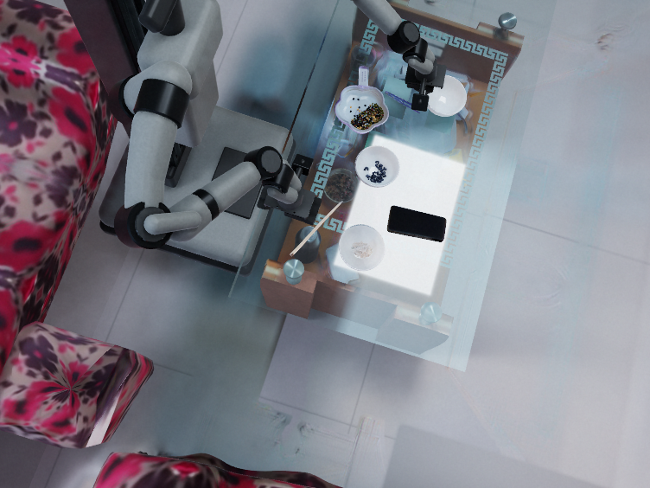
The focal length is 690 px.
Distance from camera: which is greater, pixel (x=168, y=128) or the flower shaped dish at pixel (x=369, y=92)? The flower shaped dish at pixel (x=369, y=92).
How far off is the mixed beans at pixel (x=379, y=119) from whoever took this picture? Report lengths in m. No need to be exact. 1.9 m.
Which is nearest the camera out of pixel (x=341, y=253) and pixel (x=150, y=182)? Pixel (x=150, y=182).
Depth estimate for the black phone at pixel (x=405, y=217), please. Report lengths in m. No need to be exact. 1.9 m.
